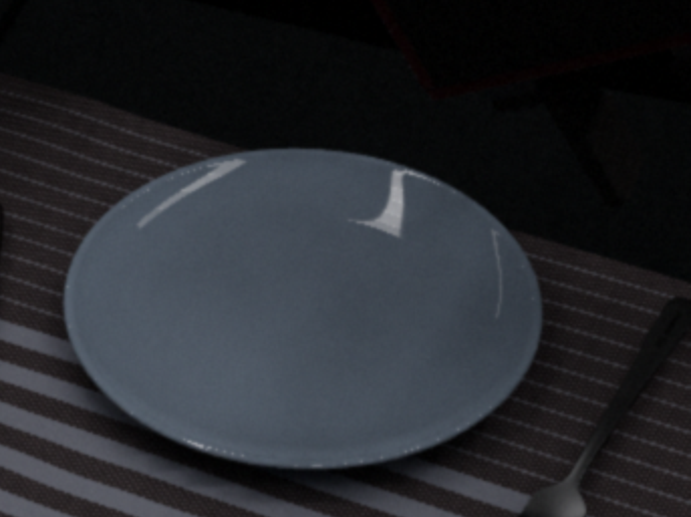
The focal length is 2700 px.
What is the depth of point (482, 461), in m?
1.09
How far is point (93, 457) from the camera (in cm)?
110.2
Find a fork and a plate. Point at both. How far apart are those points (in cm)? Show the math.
Fork: at (559, 503), depth ≈ 107.2 cm
Plate: at (333, 282), depth ≈ 115.9 cm
Offset in the image plane ≈ 12.6 cm
Depth offset = 115.9 − 107.2 = 8.7 cm
Straight-line distance = √(offset in the image plane² + depth offset²) = √(12.6² + 8.7²) = 15.3 cm
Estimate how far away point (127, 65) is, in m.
2.34
